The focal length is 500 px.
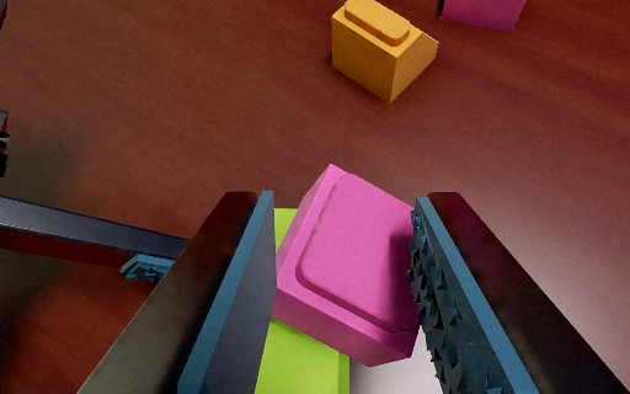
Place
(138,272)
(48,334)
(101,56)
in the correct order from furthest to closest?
(101,56)
(48,334)
(138,272)

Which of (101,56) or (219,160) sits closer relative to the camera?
(219,160)

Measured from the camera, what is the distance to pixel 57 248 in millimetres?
132

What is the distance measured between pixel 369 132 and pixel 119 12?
134mm

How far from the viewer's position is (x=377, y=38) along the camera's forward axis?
18.5 centimetres

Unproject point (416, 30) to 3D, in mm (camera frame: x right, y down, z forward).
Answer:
(38, -62, 186)

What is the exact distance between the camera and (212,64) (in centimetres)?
22.0

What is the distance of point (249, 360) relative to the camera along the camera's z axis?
64 mm

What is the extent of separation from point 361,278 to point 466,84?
140 mm

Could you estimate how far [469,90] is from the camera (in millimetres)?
208

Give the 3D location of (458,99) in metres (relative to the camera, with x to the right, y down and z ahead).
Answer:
(0.059, -0.041, 0.206)

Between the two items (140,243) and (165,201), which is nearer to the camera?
(140,243)

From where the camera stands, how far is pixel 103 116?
21.1 centimetres

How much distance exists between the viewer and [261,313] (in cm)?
7.5

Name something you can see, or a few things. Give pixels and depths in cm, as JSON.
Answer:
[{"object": "yellow sloped brick", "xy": [379, 40], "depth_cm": 18.5}]

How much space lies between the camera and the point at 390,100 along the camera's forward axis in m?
0.205

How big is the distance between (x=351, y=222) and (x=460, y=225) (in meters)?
0.031
